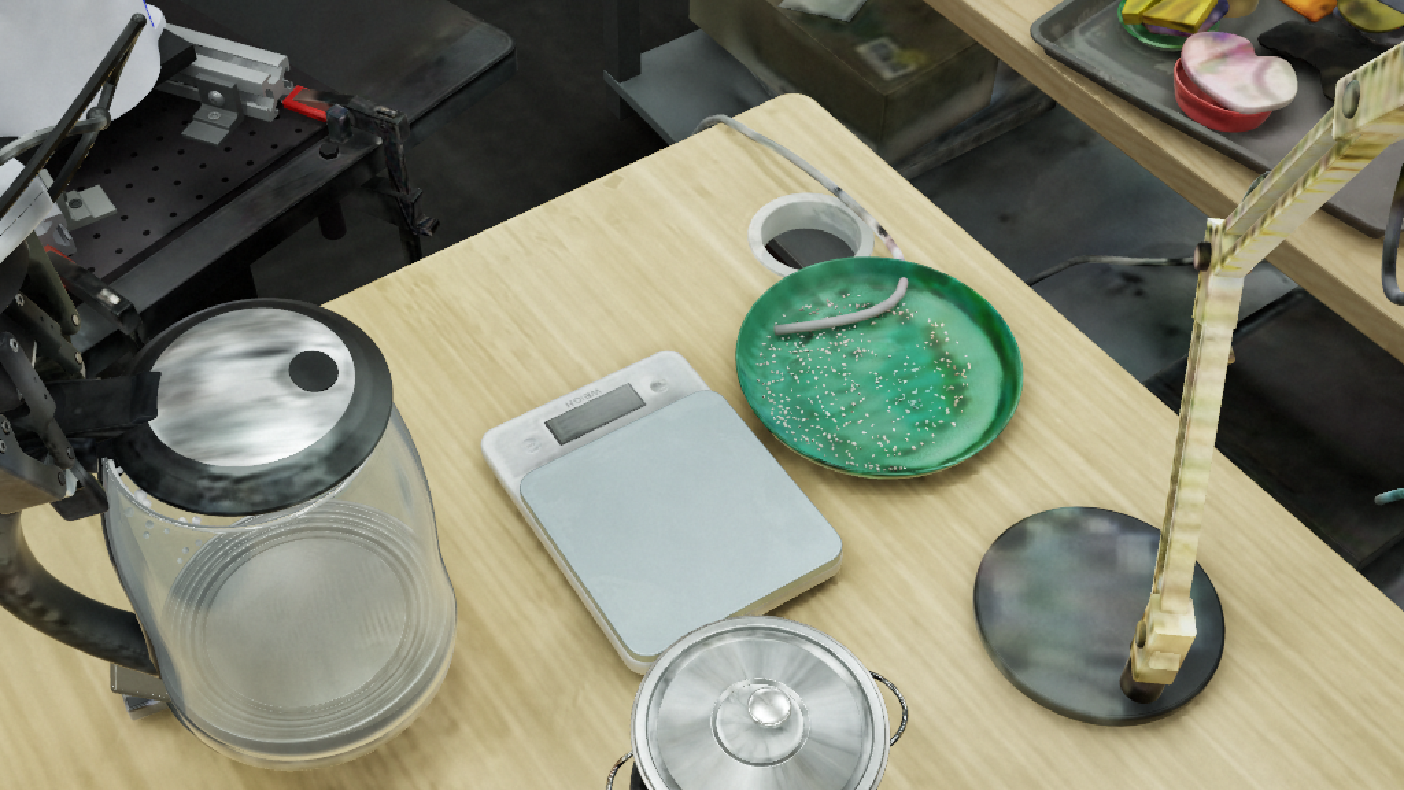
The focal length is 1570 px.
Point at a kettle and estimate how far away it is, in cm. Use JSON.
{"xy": [287, 504], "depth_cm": 66.9}
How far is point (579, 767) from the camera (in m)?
0.871
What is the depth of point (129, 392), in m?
0.692
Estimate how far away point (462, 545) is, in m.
0.965
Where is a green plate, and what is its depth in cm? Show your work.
Position in the image: (905, 398)
Opposite edges: (736, 367), (1022, 367)
Size in the image = 1022 - 736 = 286 px
True size: about 19.0 cm
Depth = focal length * true size / size in the image = 1570 * 19.0 / 286 = 104.3 cm
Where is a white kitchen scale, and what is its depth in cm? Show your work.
Position in the image: (694, 497)
Opposite edges: (562, 571), (756, 436)
Size in the image = sqrt((756 - 562)^2 + (571 - 436)^2) = 236 px
True size: about 15.1 cm
Depth = focal length * true size / size in the image = 1570 * 15.1 / 236 = 100.5 cm
